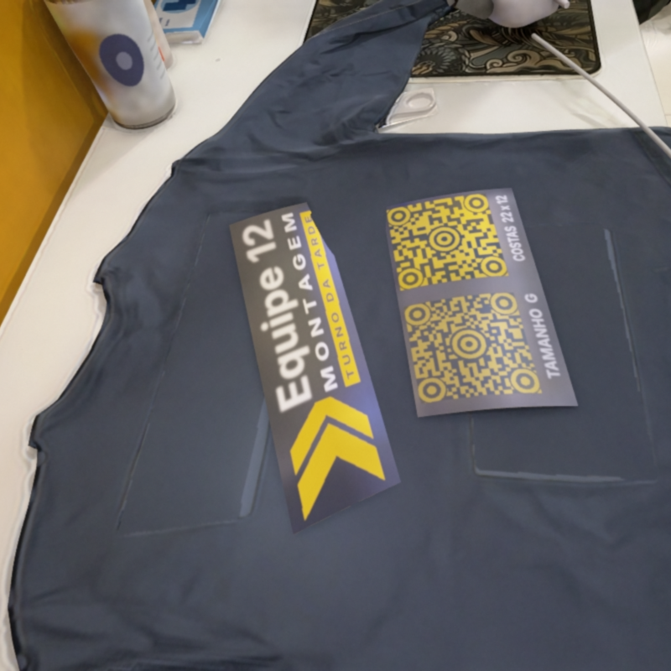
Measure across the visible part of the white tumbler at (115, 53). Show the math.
Real size: about 8.4 cm
Edge pixels: (85, 71), (154, 32)
Size in the image = sqrt((154 - 85)^2 + (71 - 32)^2) = 79 px
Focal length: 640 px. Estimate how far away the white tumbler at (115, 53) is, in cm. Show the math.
Distance = focal length * real size / size in the image = 640 * 8.4 / 79 = 68.1 cm
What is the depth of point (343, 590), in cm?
41.5
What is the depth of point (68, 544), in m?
0.451
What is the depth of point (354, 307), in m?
0.547
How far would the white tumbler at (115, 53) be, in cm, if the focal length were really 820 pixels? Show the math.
Distance = focal length * real size / size in the image = 820 * 8.4 / 79 = 87.2 cm
